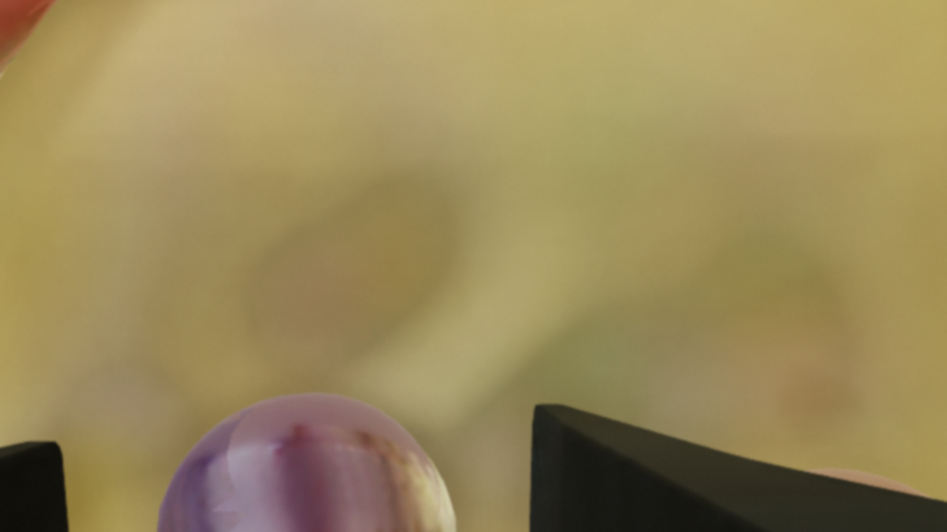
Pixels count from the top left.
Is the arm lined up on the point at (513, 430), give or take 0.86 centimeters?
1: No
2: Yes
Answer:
1
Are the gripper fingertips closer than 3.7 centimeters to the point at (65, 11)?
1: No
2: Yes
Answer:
1
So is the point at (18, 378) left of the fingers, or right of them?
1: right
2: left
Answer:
2
